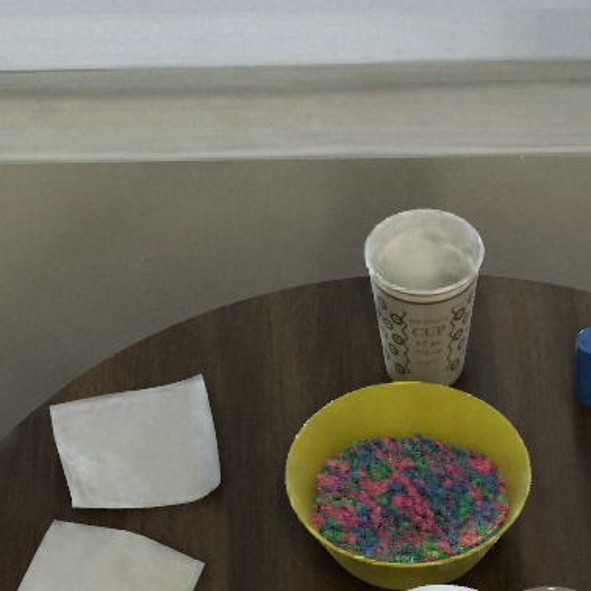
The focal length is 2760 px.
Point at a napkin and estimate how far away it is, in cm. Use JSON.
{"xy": [157, 447], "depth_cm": 209.0}
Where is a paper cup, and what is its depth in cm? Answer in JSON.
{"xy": [419, 279], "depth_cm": 212.9}
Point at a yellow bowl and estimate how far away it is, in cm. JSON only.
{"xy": [321, 444], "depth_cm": 202.5}
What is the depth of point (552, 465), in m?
2.064
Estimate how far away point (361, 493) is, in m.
2.003
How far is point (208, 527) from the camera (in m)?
2.033
